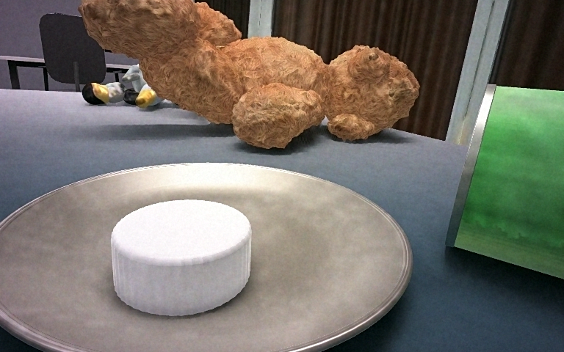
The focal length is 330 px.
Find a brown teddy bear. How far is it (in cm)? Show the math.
Location: (274, 80)
Endpoints: (94, 39), (400, 118)
Size in pixels = sqrt((400 - 94)^2 + (118 - 39)^2) = 316 px
Real size: about 29.7 cm
Distance = focal length * real size / size in pixels = 330 * 29.7 / 316 = 31.0 cm
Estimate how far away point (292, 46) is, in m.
0.338
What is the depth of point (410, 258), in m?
0.098
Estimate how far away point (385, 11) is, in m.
0.588
